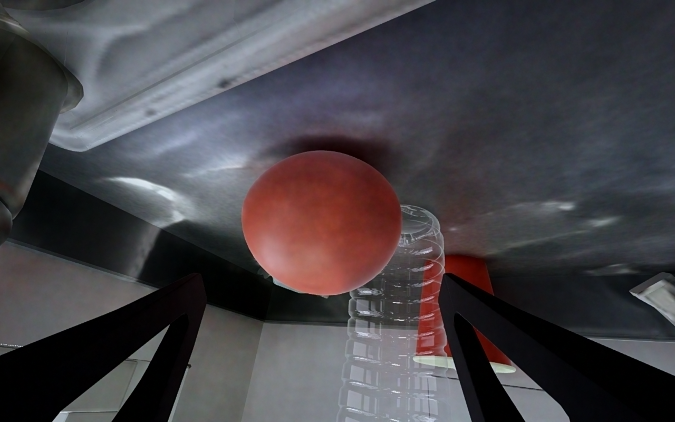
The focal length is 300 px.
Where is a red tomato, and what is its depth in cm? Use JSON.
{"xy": [308, 223], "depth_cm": 12.3}
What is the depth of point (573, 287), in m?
0.269
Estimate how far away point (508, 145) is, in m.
0.143
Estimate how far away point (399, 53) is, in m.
0.109
